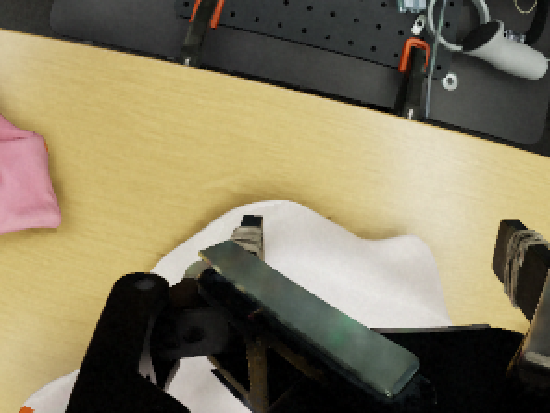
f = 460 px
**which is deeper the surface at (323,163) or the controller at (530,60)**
the controller at (530,60)

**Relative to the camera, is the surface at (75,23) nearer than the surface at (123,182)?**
nope

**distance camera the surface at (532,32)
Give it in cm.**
46.5 centimeters

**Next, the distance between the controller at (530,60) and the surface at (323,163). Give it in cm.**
28.7 centimeters

